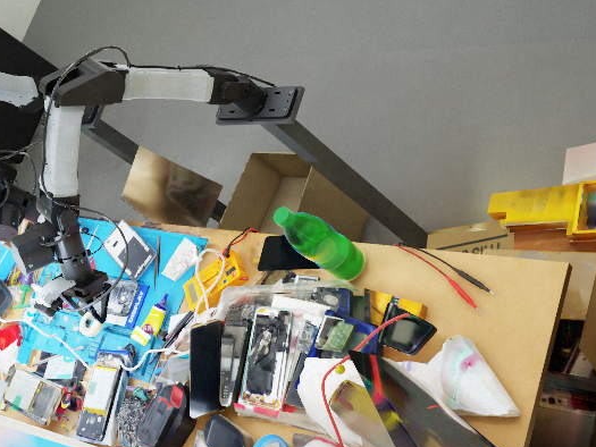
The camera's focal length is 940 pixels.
<question>Please tell me the depth of the spot at (542, 86) as seen from the camera.</question>
<answer>approx. 2.49 meters</answer>
<question>Give me the depth of the open phone at pixel (277, 365).</question>
<answer>approx. 1.61 meters</answer>
<question>Taking 1 meter as the threshold, is the yellow multimeter at pixel (227, 279) beyond it from the camera? True or false?</question>
<answer>true</answer>
<question>What's the extra depth of the spot at (338, 131) beyond the spot at (577, 328)?</question>
<answer>approx. 0.81 meters</answer>
<question>How far is the open phone at pixel (277, 365) away from the yellow multimeter at pixel (227, 279)?</question>
<answer>approx. 0.23 meters</answer>
<question>what is distance of the spot at (195, 143) to the camera</question>
<answer>approx. 3.22 meters</answer>
<question>How far is the spot at (249, 143) from me, looking through this camera?</question>
<answer>approx. 3.06 meters</answer>
